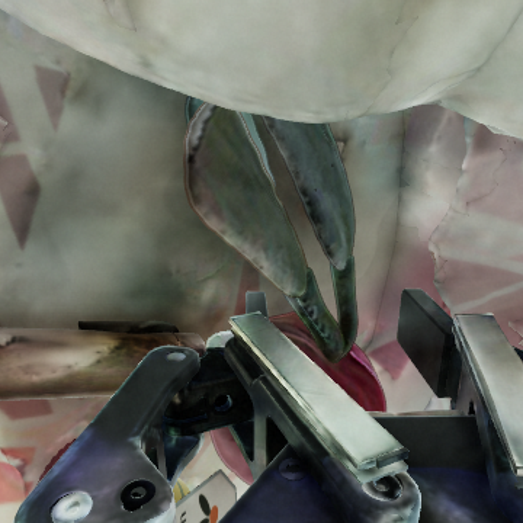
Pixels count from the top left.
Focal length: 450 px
How do I reposition the tool tip sideways and up or down so it's aimed at the point at (x=413, y=382)? Report lengths in mm.
Answer: Right 61 mm, down 71 mm.
Estimate how much forward motion is left before the fingertips draw even with the point at (x=382, y=175). Report lengths in mm.
Answer: 79 mm.
Tell me how far the end effector's fingertips are from the point at (x=321, y=260). Report lengths in mm.
Answer: 64 mm.
distance left right from fingers to the point at (x=382, y=175)? Report lengths in mm.
Answer: Right 41 mm.
In the wrist camera image, does the gripper need to move up or down to point straight at the point at (x=382, y=175)?
Answer: Up.
